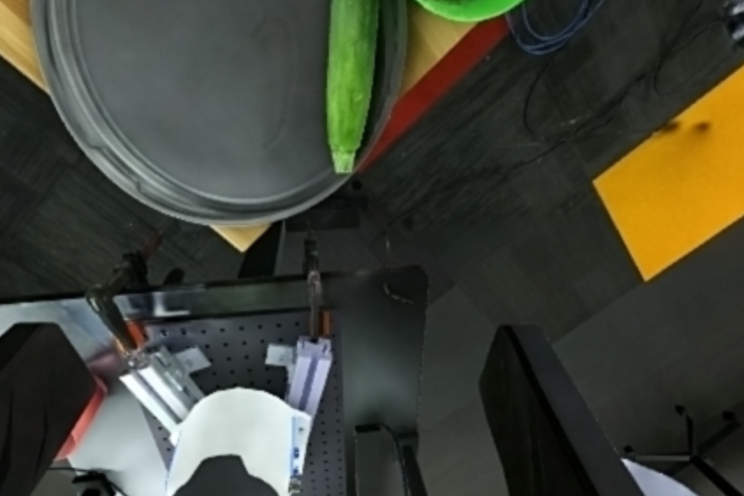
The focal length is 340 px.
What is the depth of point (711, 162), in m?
1.286
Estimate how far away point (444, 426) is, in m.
1.784
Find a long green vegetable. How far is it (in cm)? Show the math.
Position in the image: (347, 120)
Opposite edges: (329, 59), (374, 62)
Apparent span = sqrt((374 - 329)**2 + (62 - 59)**2) = 45 px
Real span ~ 4.3 cm
Distance = focal length * real span / apparent span = 340 * 4.3 / 45 = 32.5 cm
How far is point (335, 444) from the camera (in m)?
0.598
